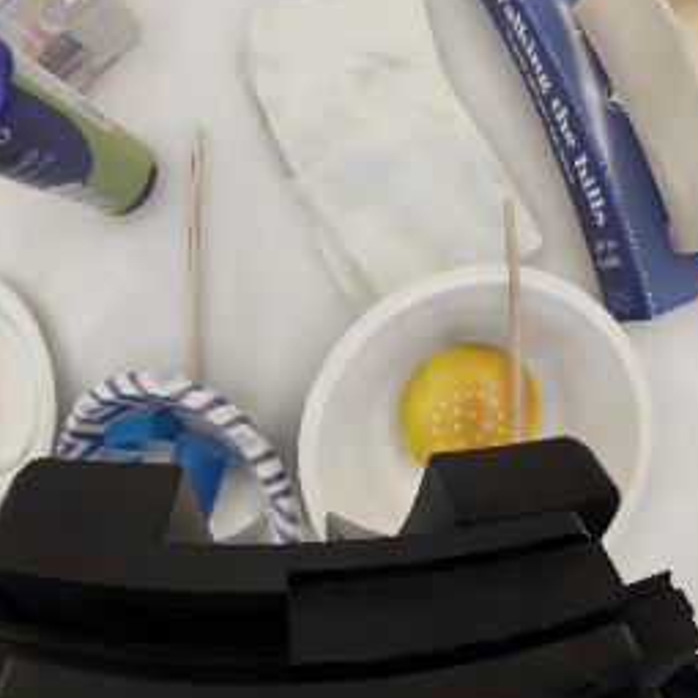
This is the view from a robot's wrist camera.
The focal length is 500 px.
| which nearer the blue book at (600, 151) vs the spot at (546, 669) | the spot at (546, 669) |
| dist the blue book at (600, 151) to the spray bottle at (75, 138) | 234 mm |
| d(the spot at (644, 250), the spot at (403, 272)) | 119 mm |
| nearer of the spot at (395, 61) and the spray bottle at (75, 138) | the spray bottle at (75, 138) |
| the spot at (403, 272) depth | 244 mm |
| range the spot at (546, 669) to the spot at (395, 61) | 263 mm |
